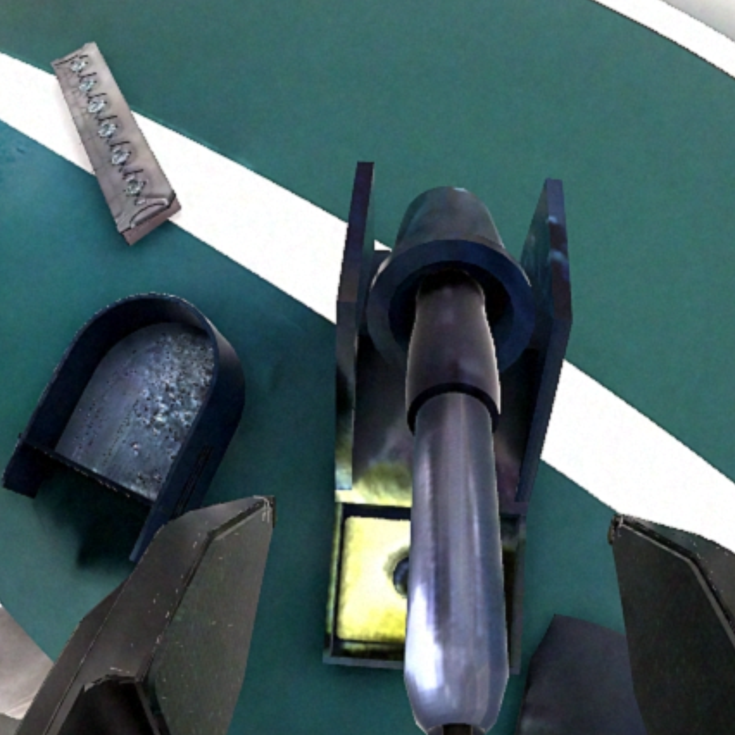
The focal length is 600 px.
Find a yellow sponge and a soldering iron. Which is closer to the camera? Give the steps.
Yellow sponge: pixel (371, 544), depth: about 23.5 cm
Soldering iron: pixel (446, 335), depth: about 13.5 cm
Depths: 13.5 < 23.5
Answer: soldering iron
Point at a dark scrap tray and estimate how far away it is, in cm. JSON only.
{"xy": [97, 416], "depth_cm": 25.3}
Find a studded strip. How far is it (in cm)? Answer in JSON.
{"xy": [156, 207], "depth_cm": 27.4}
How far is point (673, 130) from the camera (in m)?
0.319
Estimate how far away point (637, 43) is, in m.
0.344
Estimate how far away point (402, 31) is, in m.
0.335
